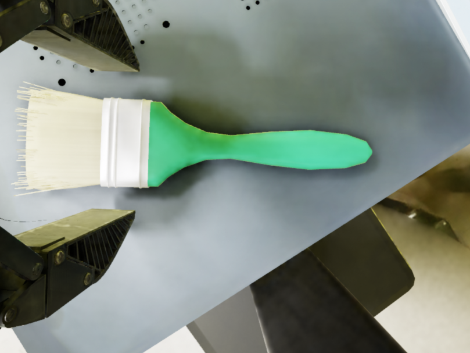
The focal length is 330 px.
> Would a 50 cm advance of the TCP along its approach vector fall short of the spot at [280, 347]?
no
> The spot at [127, 238] is how far from the camera in cm? Round it.
20 cm
> How far past the fingertips, in the pointing direction, is the spot at [390, 339] in cm? Round it.
19 cm
> sideways offset the spot at [280, 347] vs gripper
Use cm. Round it.
right 9 cm
> which direction should the robot hand go, and how much, to face the spot at [390, 339] straight on
Use cm. Round it.
right 21 cm, down 22 cm
> What vertical correction in the tool frame aligns the tool tip with the spot at [280, 347] in cm? Round it.
down 28 cm
